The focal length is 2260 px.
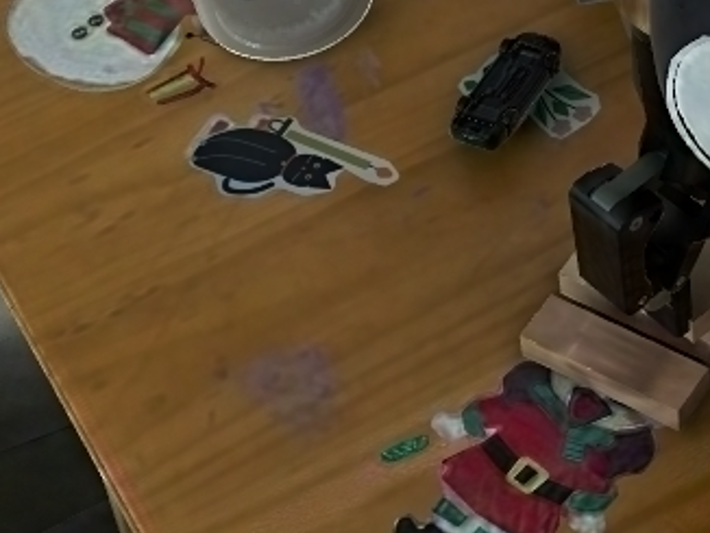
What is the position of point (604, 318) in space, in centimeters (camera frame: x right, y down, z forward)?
(10.5, 2.2, 94.7)

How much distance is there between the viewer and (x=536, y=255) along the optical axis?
97.2cm

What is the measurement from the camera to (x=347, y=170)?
1.01 meters

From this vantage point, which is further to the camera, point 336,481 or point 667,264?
point 336,481

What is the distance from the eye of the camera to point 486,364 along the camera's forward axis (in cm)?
94.1

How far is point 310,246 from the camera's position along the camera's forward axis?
991 millimetres

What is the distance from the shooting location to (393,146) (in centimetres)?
102.0

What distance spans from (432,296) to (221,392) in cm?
9.9

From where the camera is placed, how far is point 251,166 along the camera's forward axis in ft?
3.36

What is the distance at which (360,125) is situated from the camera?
40.57 inches

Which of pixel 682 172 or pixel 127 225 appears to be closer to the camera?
pixel 682 172

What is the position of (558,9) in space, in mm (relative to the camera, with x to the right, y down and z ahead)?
(95, -120, 1057)

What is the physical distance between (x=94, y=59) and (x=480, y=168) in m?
0.20

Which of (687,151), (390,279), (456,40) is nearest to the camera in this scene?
(687,151)

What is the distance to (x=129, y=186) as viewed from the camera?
1.03m

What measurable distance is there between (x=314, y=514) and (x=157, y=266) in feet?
0.49

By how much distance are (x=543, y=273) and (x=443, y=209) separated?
5.8cm
